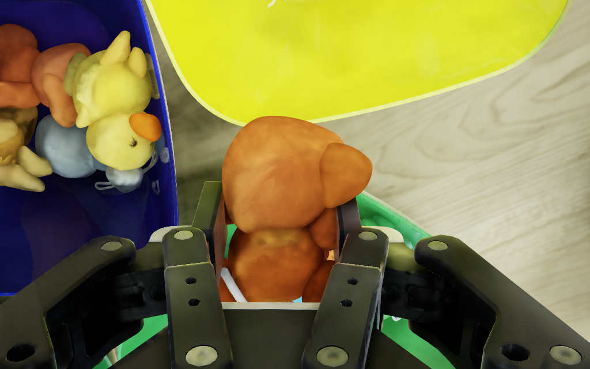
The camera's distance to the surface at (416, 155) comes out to 41 cm.
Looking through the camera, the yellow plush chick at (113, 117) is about 34 cm away.
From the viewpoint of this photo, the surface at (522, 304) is 14 cm away.
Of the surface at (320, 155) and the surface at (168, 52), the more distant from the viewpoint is the surface at (168, 52).
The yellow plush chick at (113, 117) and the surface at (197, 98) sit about 6 cm from each other.
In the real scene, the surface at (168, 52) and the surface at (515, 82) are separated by 22 cm, point to point.
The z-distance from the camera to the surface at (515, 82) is 39 cm.
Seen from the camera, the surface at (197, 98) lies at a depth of 31 cm.
